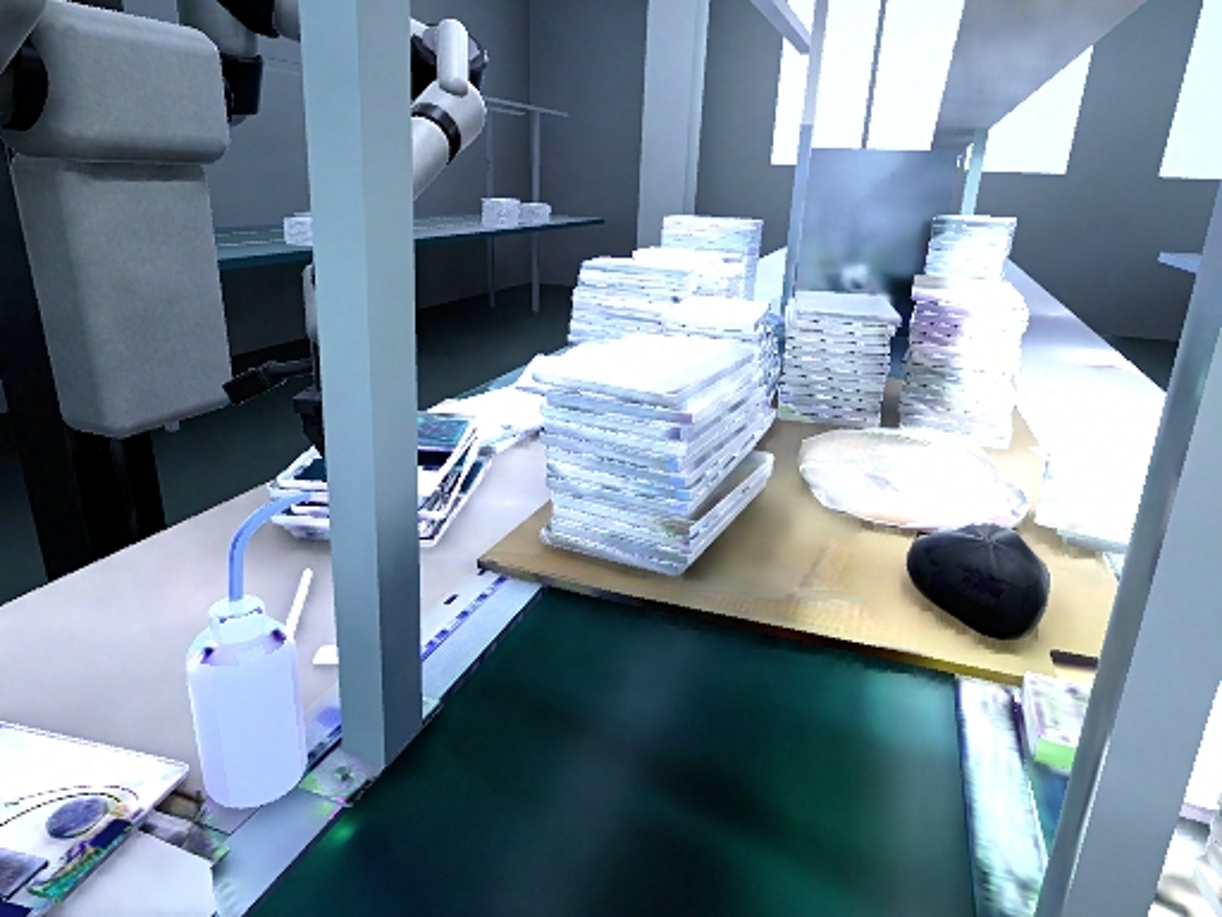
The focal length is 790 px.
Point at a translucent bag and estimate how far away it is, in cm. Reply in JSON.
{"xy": [943, 469], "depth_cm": 97.6}
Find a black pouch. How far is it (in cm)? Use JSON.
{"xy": [986, 564], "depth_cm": 67.7}
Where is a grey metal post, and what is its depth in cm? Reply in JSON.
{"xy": [363, 392], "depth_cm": 43.0}
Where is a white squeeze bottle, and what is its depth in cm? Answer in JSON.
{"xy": [223, 679], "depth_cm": 44.2}
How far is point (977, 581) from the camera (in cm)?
66.4
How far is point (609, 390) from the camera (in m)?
0.735
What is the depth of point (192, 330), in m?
0.887
